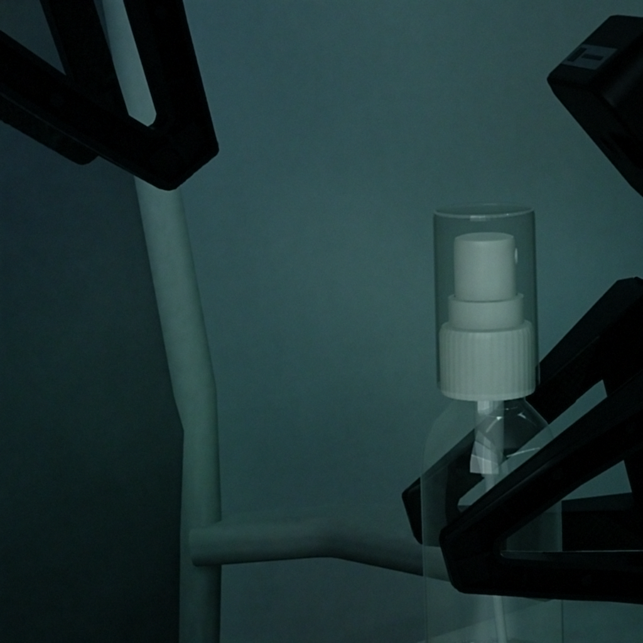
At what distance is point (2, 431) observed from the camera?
111.3cm

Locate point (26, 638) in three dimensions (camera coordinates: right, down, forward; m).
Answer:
(-0.159, 0.171, 1.152)

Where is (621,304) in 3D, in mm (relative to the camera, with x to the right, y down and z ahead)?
(73, -4, 518)

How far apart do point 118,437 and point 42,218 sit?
0.409ft

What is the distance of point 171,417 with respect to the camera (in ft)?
3.83

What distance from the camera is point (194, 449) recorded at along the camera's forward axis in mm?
1174

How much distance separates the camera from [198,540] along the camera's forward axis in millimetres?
1179

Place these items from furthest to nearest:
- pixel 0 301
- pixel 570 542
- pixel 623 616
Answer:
pixel 0 301, pixel 623 616, pixel 570 542

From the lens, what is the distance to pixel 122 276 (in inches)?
45.58

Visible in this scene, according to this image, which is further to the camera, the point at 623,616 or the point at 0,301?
the point at 0,301

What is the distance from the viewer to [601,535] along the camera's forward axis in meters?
0.52

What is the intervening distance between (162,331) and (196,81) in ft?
2.53

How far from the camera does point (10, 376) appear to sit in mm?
1118

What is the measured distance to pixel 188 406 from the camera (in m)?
1.17

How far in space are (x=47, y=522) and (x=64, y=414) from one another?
2.31 inches

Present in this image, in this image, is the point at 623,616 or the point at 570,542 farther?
the point at 623,616

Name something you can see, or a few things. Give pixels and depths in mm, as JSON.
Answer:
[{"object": "clear bottle cover", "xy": [478, 294], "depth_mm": 475}]

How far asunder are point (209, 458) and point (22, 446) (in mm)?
112
